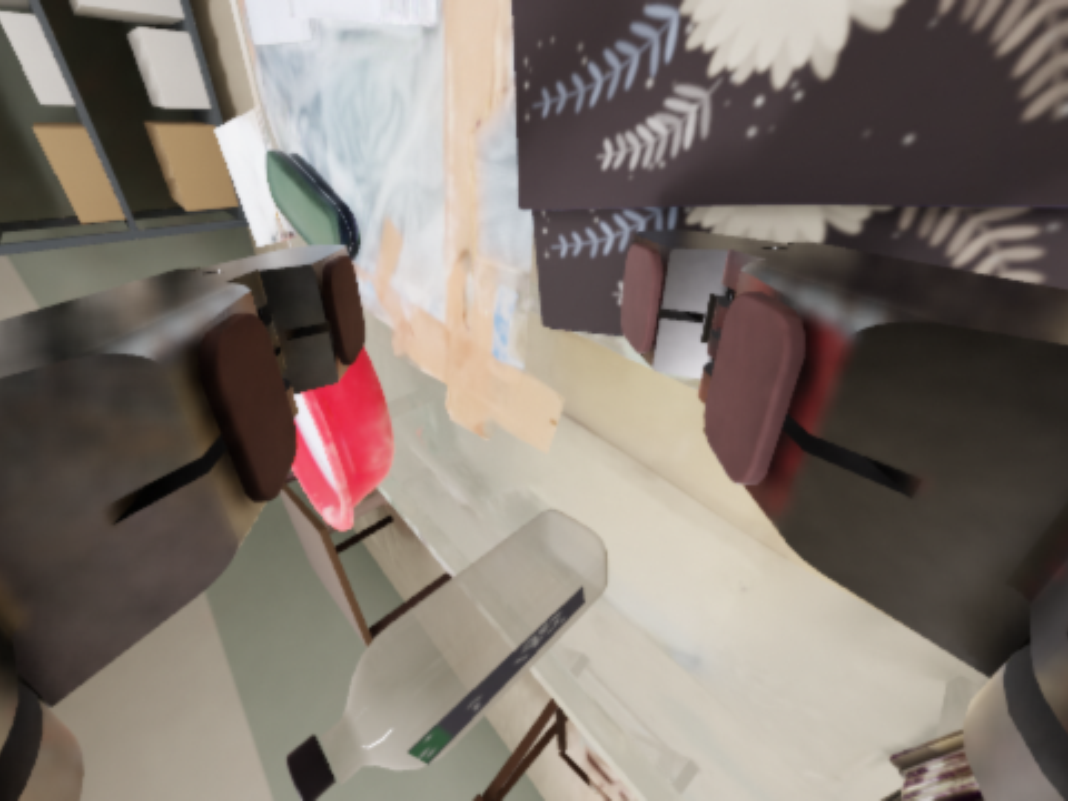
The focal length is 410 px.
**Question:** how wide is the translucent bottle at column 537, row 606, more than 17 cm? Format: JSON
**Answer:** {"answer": false}

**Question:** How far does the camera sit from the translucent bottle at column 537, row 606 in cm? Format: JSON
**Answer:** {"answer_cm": 28.4}

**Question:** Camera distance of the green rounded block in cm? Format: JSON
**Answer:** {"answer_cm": 48.3}

